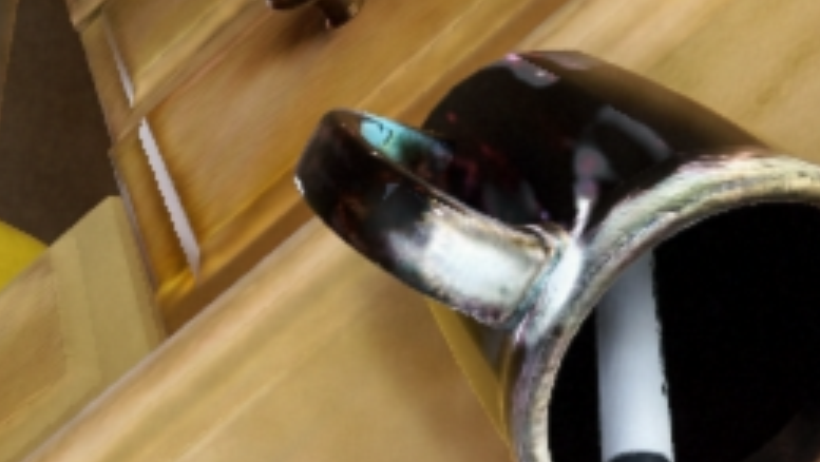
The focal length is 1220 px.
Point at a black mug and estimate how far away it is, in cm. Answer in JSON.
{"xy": [751, 324], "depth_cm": 24.4}
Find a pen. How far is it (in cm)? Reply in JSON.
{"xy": [641, 362], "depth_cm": 21.1}
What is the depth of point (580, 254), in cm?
18.3
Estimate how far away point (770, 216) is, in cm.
23.4
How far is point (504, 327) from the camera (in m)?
0.189
